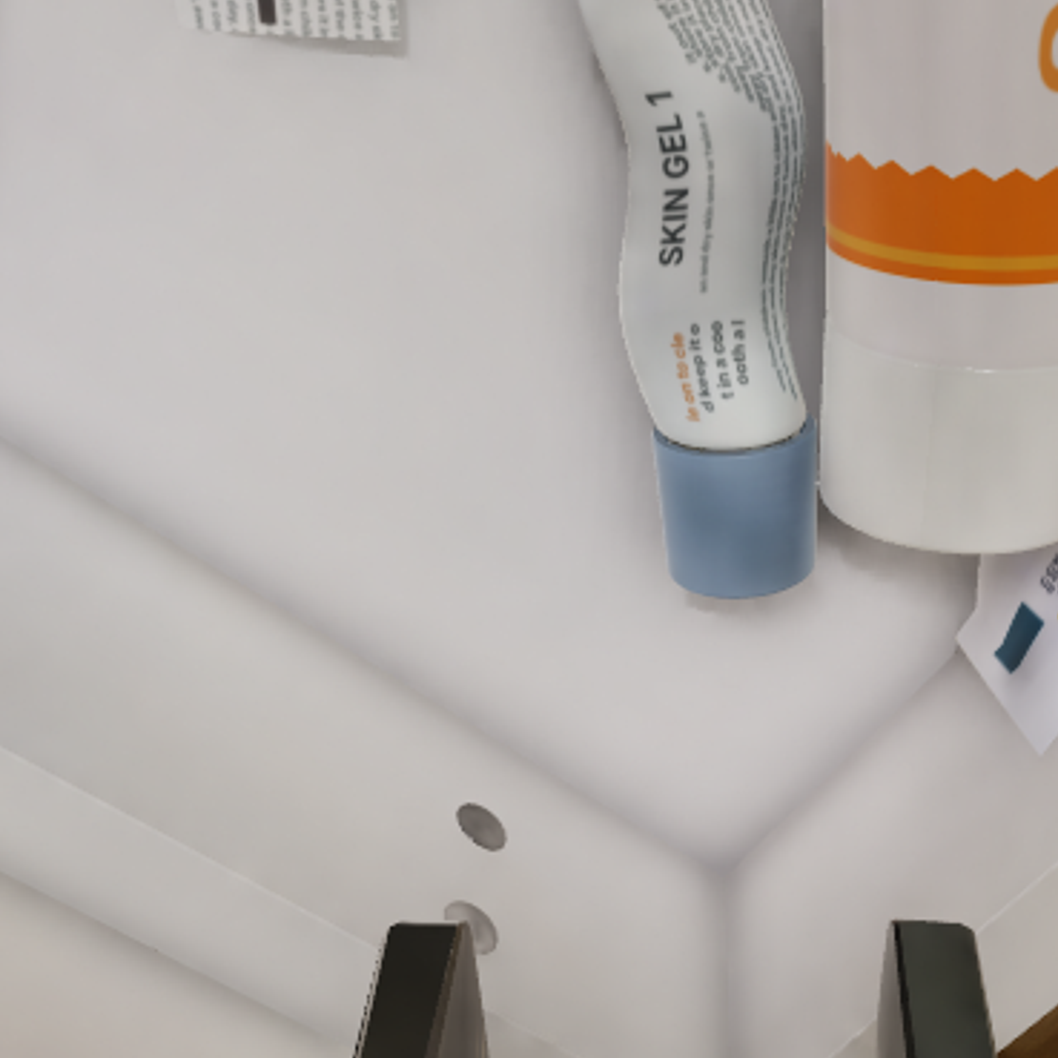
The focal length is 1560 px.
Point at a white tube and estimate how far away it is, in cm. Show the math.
Location: (709, 107)
Edges: (630, 170), (808, 146)
Apparent size = √((808 - 630)² + (170 - 146)²) = 180 px
Actual size ≈ 2.1 cm
Distance from the camera = focal length · actual size / apparent size = 1560 · 2.1 / 180 = 18.2 cm
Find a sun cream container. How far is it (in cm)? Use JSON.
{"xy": [976, 242], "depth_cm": 15.9}
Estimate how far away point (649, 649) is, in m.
0.224
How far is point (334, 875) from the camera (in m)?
0.188
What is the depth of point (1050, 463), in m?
0.173
